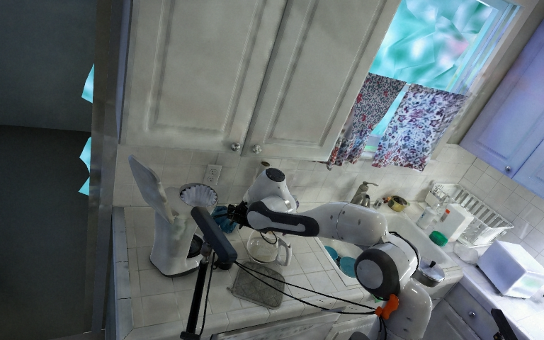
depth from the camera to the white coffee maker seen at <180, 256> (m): 1.15
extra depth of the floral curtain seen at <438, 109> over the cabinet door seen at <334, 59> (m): 0.74
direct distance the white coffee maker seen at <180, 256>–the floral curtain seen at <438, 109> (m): 1.52
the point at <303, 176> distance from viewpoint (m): 1.76
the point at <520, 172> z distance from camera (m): 1.85
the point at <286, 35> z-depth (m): 0.93
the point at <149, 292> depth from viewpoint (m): 1.12
